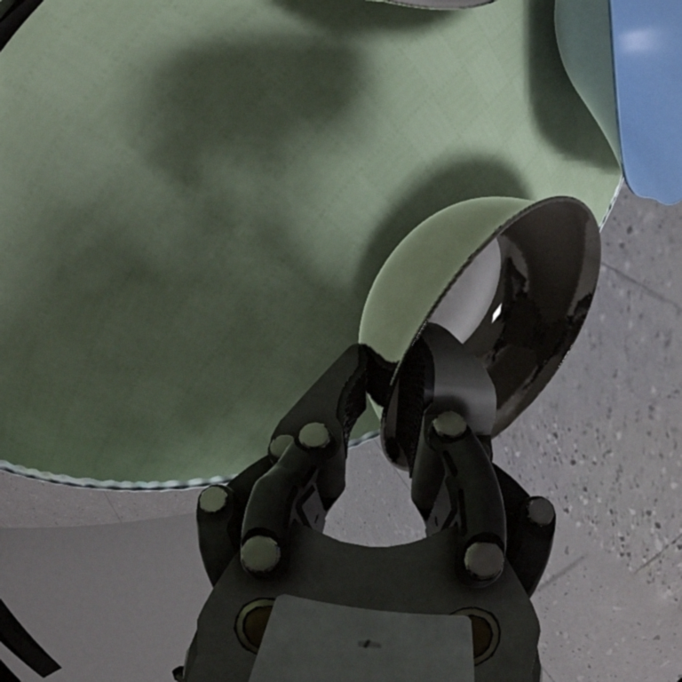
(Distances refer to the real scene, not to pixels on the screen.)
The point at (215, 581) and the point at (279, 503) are 3 cm apart.
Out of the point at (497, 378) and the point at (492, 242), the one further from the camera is the point at (497, 378).
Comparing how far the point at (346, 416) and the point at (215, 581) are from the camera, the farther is the point at (346, 416).
